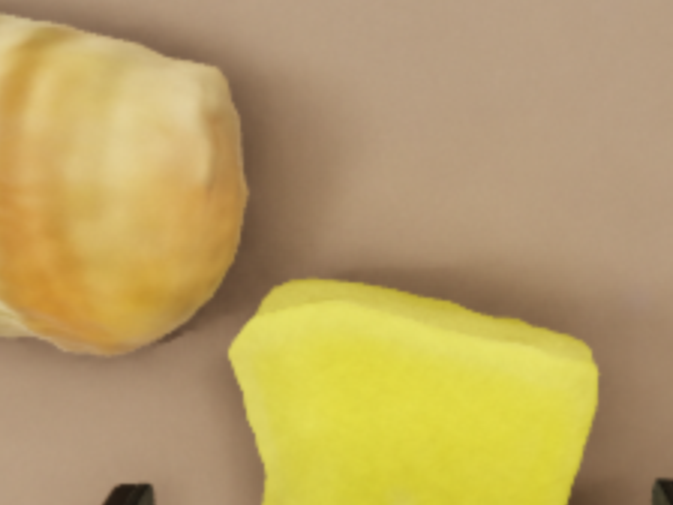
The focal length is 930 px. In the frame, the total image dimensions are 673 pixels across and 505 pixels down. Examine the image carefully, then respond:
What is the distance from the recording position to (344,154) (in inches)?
6.72

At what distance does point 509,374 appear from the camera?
0.145 meters

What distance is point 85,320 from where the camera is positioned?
159 mm

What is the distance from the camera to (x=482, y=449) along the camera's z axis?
0.496 ft

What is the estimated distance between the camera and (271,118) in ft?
0.559

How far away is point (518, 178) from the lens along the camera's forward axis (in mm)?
168

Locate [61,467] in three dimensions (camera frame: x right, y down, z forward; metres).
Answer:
(-0.055, 0.044, 0.192)

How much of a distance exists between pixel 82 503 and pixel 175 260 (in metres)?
0.069

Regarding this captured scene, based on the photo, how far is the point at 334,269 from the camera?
0.176m

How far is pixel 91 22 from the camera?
16.9cm

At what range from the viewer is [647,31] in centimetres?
16.0

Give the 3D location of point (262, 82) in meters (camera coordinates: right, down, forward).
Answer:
(-0.013, -0.030, 0.169)

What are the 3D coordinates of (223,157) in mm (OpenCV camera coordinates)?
(-18, -15, 151)
